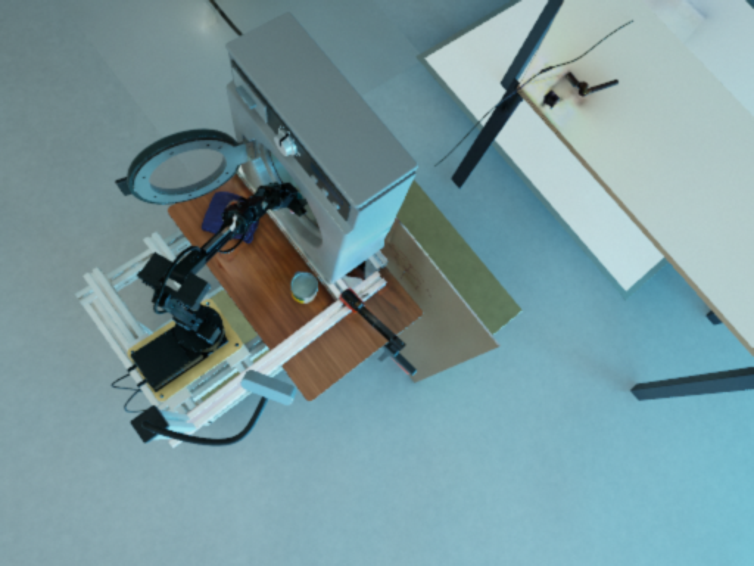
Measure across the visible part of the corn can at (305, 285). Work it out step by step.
Real span ≈ 6.7 cm
Opposite edges: (290, 283), (317, 287)
Span in the image = √((317 − 290)² + (287 − 283)²) = 27 px
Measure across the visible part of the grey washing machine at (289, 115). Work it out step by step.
Real span ≈ 47.7 cm
Opposite edges: (231, 41), (384, 237)
Span in the image = √((384 − 231)² + (237 − 41)²) = 249 px
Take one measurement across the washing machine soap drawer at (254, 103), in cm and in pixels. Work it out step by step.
Real span ≈ 10.1 cm
Opposite edges: (234, 77), (267, 119)
Span in the image = √((267 − 234)² + (119 − 77)²) = 53 px
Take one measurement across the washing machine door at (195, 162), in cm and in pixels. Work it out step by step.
Real span ≈ 27.3 cm
Opposite edges: (119, 188), (245, 146)
Span in the image = √((245 − 119)² + (188 − 146)²) = 133 px
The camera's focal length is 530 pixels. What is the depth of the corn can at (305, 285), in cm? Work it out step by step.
Depth = focal length × real span ÷ span in the image = 530 × 6.7 ÷ 27 = 131.5 cm
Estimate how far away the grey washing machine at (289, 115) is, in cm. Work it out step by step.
Depth = focal length × real span ÷ span in the image = 530 × 47.7 ÷ 249 = 101.5 cm
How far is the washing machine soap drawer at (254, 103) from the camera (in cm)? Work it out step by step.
Depth = focal length × real span ÷ span in the image = 530 × 10.1 ÷ 53 = 101.0 cm
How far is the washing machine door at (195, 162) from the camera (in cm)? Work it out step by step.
Depth = focal length × real span ÷ span in the image = 530 × 27.3 ÷ 133 = 108.8 cm
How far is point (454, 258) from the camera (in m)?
1.578
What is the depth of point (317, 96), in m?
0.930
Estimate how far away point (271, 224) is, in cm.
136.3
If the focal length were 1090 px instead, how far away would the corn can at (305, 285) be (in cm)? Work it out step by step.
Depth = focal length × real span ÷ span in the image = 1090 × 6.7 ÷ 27 = 270.5 cm
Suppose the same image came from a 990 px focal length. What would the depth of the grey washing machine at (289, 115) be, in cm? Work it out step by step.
Depth = focal length × real span ÷ span in the image = 990 × 47.7 ÷ 249 = 189.7 cm
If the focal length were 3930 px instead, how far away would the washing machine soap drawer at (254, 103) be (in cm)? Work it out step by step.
Depth = focal length × real span ÷ span in the image = 3930 × 10.1 ÷ 53 = 748.9 cm
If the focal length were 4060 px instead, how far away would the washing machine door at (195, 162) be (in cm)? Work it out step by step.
Depth = focal length × real span ÷ span in the image = 4060 × 27.3 ÷ 133 = 833.4 cm
